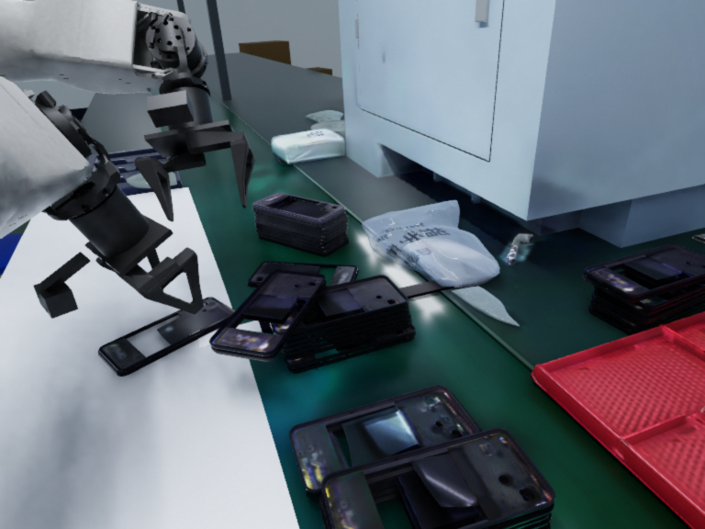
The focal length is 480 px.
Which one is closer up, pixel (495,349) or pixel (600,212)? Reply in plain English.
Of pixel (600,212) and pixel (495,349), the one nearer the lens is pixel (495,349).

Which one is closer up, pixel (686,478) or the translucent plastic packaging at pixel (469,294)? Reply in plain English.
Of the translucent plastic packaging at pixel (469,294) and pixel (686,478), the one nearer the lens is pixel (686,478).

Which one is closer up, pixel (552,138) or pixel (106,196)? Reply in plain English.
Of pixel (106,196) and pixel (552,138), the one nearer the lens is pixel (106,196).

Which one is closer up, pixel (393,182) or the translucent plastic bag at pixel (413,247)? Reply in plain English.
Of the translucent plastic bag at pixel (413,247) and pixel (393,182), the one nearer the lens is the translucent plastic bag at pixel (413,247).

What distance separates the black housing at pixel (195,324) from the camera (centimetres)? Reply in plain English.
The black housing at pixel (195,324) has a depth from the camera of 60.7 centimetres.

